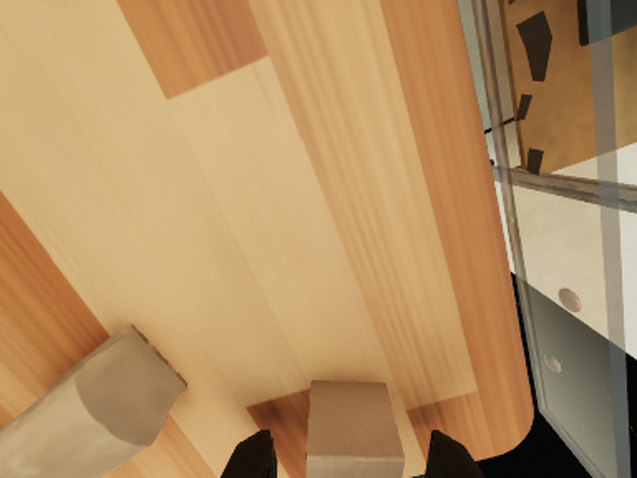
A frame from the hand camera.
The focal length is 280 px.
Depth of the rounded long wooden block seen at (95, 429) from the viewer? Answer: ~8.3 cm
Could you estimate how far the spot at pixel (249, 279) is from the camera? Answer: ~9.5 cm
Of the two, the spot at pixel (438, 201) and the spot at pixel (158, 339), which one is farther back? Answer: the spot at pixel (158, 339)
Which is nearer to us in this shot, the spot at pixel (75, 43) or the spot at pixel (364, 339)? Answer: the spot at pixel (75, 43)
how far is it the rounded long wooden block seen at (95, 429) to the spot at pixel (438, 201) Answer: ~12.0 cm
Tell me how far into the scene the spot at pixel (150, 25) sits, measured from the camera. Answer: ~7.2 cm
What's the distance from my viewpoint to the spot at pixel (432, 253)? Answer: ~8.9 cm
